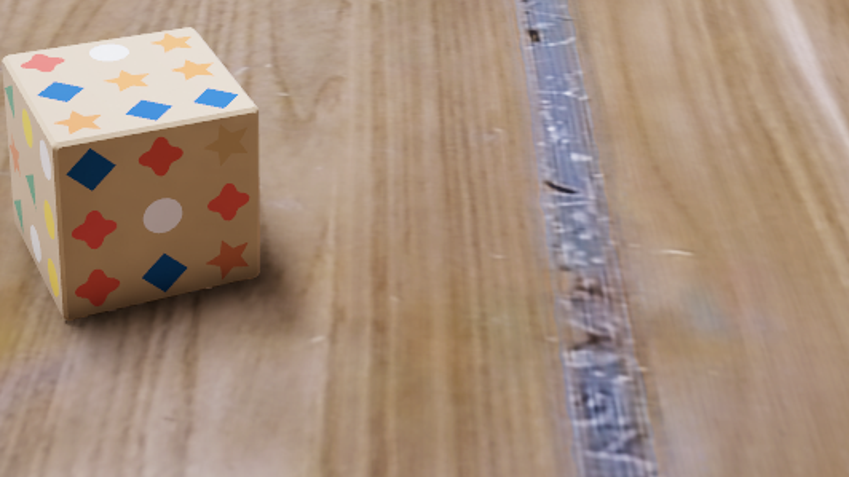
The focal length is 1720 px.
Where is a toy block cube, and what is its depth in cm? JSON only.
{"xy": [83, 157], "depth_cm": 45.1}
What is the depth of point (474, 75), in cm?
62.3
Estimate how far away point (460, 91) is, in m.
0.611
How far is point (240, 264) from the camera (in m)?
0.491
